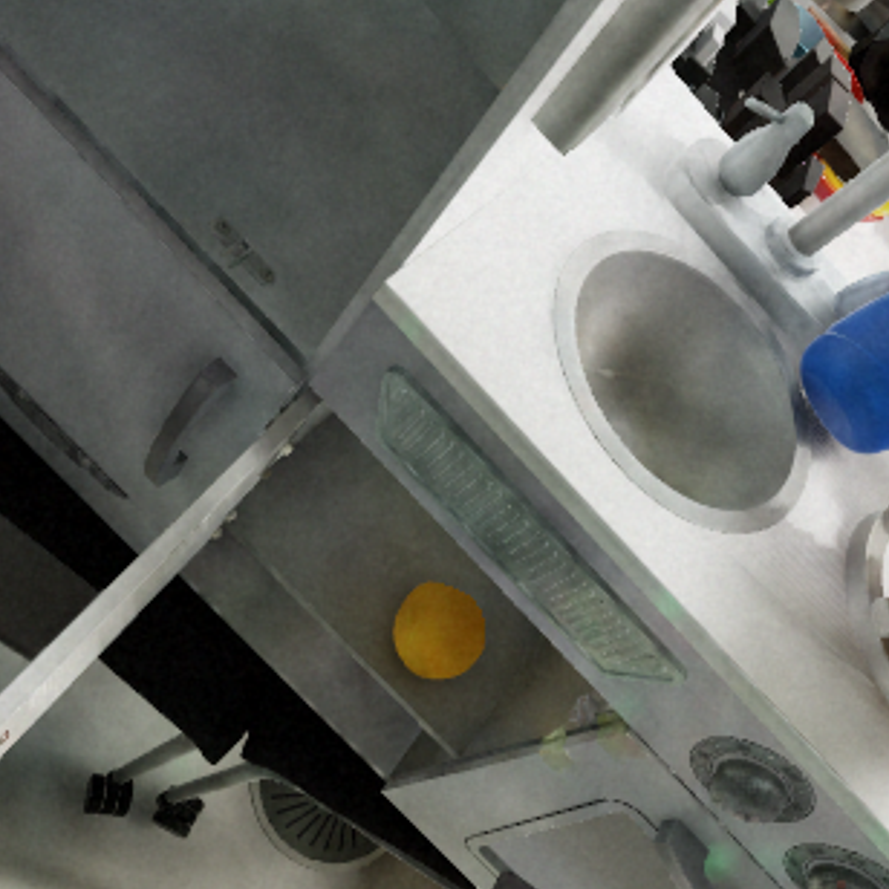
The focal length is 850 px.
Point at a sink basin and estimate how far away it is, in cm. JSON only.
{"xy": [714, 419], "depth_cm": 46.9}
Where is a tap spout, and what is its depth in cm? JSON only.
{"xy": [832, 217], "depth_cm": 43.7}
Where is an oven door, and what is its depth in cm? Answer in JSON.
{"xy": [636, 841], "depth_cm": 52.3}
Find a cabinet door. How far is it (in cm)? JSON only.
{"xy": [148, 396], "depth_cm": 49.6}
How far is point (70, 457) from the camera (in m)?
0.602
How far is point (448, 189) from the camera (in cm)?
30.8
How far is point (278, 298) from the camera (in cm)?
41.9
